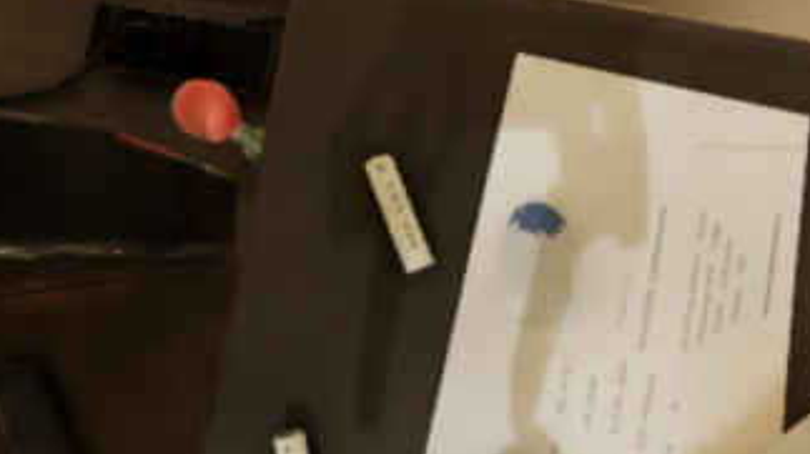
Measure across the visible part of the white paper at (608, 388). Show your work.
Real span ≈ 12.4 cm
Endpoints: (449, 354), (782, 427)
Apparent span = √((782 − 449)² + (427 − 354)²) = 341 px
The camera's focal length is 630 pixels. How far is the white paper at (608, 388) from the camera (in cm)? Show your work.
Depth = focal length × real span ÷ apparent span = 630 × 12.4 ÷ 341 = 22.9 cm
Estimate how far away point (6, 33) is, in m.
0.480
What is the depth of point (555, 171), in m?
0.238
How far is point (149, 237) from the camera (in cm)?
29.0
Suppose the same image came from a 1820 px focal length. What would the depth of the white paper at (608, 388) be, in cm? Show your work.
Depth = focal length × real span ÷ apparent span = 1820 × 12.4 ÷ 341 = 66.2 cm
